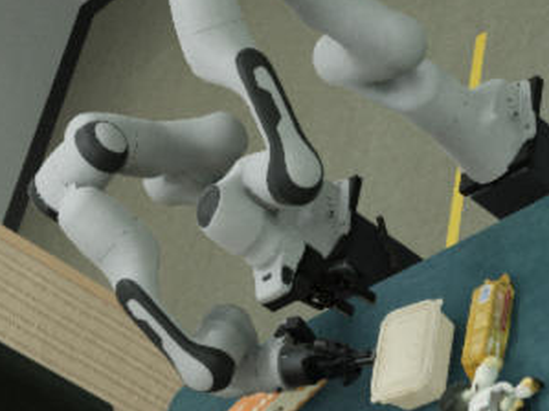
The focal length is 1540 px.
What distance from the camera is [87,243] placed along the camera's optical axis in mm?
2683

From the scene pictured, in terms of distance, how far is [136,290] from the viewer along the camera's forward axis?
8.730 ft

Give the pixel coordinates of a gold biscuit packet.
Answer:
(485, 309)

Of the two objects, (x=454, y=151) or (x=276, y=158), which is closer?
(x=276, y=158)

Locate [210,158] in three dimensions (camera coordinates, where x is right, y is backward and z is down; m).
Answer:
(-0.122, -2.953, -0.089)

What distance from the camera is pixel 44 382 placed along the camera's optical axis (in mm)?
1428

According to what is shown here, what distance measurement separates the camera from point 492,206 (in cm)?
286.2

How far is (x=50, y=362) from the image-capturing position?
143.78 inches

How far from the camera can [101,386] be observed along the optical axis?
3.723 meters

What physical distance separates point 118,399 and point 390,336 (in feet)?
4.050

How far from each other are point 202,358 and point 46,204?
0.401 m

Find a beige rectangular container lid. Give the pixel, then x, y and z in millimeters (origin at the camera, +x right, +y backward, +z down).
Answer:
(404,364), at (221, -2605, 269)

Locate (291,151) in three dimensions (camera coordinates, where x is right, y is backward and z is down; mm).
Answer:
(26, -2419, -85)

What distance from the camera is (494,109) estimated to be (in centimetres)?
277.0

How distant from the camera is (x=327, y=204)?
10.346 feet

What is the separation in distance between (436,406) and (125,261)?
589 mm

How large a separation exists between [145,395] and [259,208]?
1427 mm

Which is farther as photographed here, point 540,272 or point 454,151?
point 454,151
